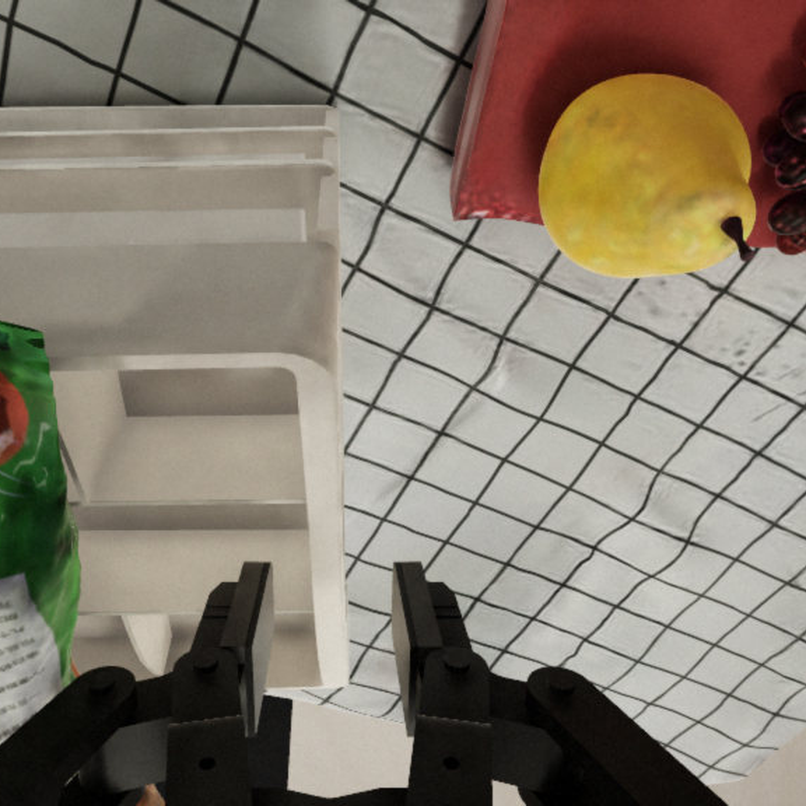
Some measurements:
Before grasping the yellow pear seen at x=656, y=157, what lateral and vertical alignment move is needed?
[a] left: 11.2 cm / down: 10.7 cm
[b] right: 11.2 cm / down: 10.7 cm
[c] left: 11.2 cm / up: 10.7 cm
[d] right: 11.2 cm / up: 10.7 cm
d
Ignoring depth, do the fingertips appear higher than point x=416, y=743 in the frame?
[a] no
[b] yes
b
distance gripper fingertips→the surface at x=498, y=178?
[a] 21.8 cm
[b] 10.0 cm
a
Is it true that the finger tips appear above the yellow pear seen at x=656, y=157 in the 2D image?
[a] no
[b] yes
a
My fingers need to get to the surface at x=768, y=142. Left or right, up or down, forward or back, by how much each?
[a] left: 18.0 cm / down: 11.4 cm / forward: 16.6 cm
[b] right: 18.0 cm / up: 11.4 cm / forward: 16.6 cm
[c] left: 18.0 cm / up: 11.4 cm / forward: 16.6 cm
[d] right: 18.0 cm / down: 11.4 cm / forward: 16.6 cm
b
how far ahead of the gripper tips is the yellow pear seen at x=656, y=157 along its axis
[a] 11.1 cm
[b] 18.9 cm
a
